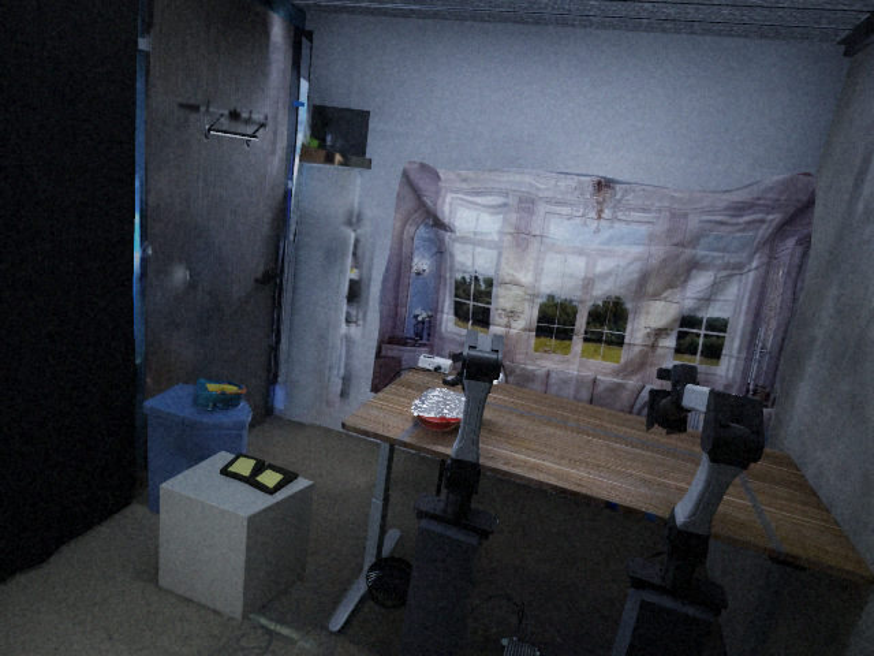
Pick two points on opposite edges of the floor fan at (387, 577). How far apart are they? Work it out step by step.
Actual size ≈ 20.0 cm
Endpoints: (383, 608), (391, 556)
Size in the image = sqrt((391 - 383)^2 + (608 - 556)^2) = 53 px
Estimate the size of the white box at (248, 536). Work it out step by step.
Actual size ≈ 54.2 cm
Endpoints: (159, 529), (308, 542)
Size in the image = sqrt((308 - 159)^2 + (542 - 529)^2) = 150 px
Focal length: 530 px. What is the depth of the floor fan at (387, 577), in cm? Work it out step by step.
Distance = focal length * actual size / size in the image = 530 * 20.0 / 53 = 200.0 cm
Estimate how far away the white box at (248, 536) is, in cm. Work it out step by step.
Distance = focal length * actual size / size in the image = 530 * 54.2 / 150 = 191.5 cm
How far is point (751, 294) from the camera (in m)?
1.965
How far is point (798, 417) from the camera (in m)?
1.963
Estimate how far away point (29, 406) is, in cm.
185.0
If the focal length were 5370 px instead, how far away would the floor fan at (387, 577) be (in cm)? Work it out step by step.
Distance = focal length * actual size / size in the image = 5370 * 20.0 / 53 = 2026.4 cm
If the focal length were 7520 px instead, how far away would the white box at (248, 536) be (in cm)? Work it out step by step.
Distance = focal length * actual size / size in the image = 7520 * 54.2 / 150 = 2717.2 cm
